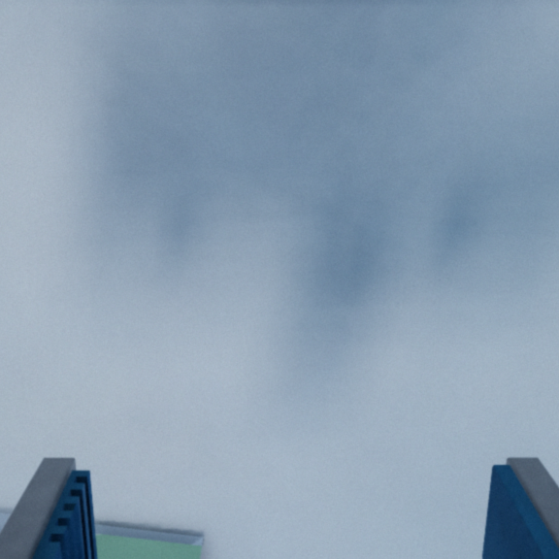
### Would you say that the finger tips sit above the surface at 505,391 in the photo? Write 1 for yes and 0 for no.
0

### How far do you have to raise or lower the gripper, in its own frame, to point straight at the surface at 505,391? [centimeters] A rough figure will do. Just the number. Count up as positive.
-3

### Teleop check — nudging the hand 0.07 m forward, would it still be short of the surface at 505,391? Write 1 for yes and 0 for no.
1

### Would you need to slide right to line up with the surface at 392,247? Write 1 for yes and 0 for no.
1

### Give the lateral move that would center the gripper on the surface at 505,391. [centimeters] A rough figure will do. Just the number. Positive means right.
8

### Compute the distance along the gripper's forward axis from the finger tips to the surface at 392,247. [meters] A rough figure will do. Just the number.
0.11

